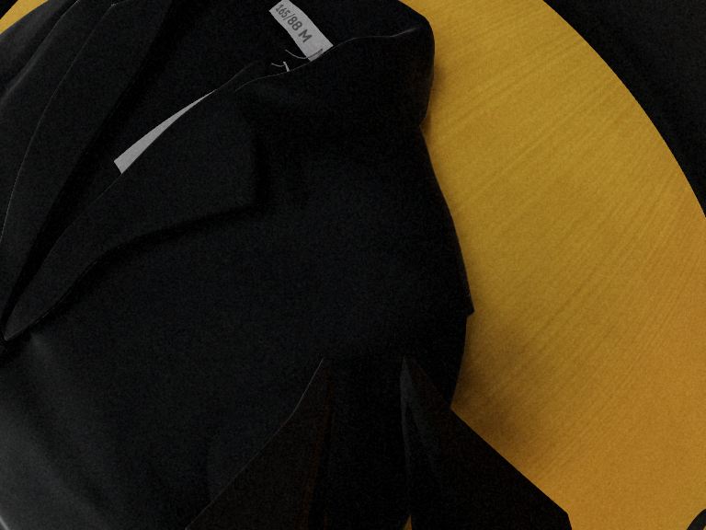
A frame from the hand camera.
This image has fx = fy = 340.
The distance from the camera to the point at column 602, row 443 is 15.6 cm.
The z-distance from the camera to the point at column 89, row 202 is 16.3 cm.
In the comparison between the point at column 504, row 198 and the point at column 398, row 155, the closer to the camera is the point at column 398, row 155.
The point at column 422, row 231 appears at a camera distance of 14.6 cm.
